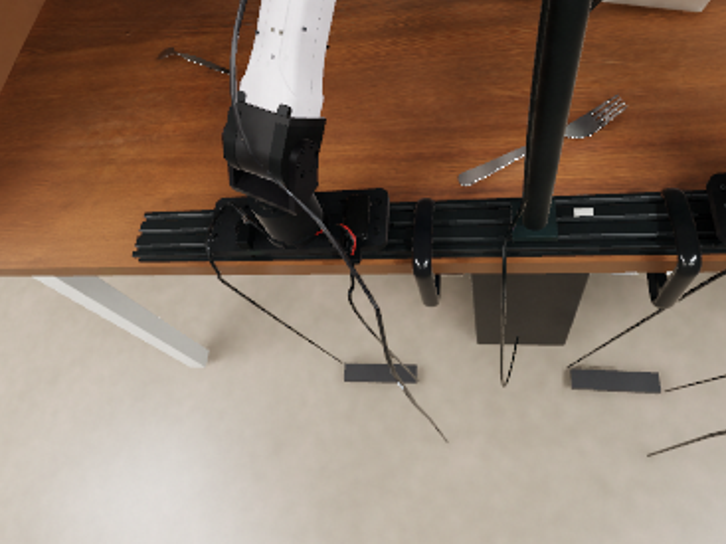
which nearer pixel (481, 331) or pixel (184, 390) ... pixel (481, 331)
which nearer pixel (612, 119) or pixel (214, 333) ... pixel (612, 119)
which nearer pixel (206, 463) or pixel (368, 52) ... pixel (368, 52)
viewer distance to pixel (420, 539) (metres) ... 1.2
